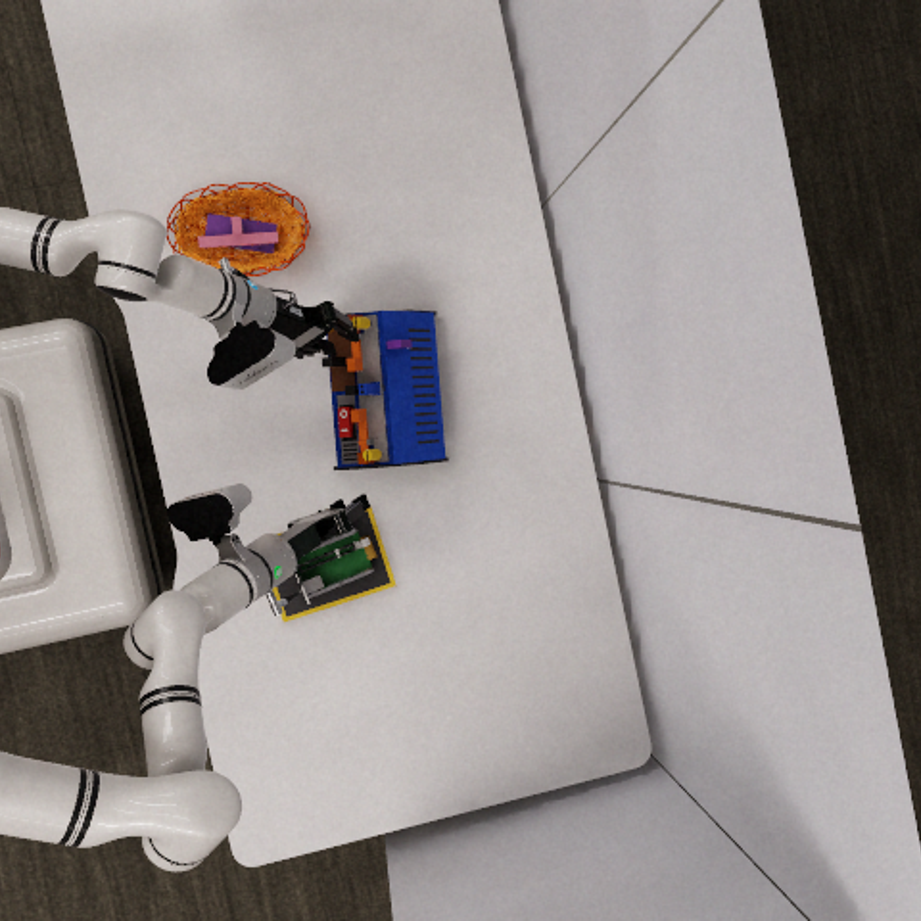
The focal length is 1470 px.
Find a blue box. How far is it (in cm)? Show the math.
Location: (411, 327)
Edge pixels: (380, 311), (391, 465)
Span in pixels = √((391 − 380)² + (465 − 311)²) = 154 px
Actual span ≈ 19.3 cm
Distance = focal length × actual span / span in pixels = 1470 × 19.3 / 154 = 184.2 cm
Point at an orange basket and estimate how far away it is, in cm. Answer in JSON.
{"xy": [277, 215], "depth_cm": 193.6}
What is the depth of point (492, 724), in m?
2.013
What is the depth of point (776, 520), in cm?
125.4
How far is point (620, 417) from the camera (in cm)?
185.1
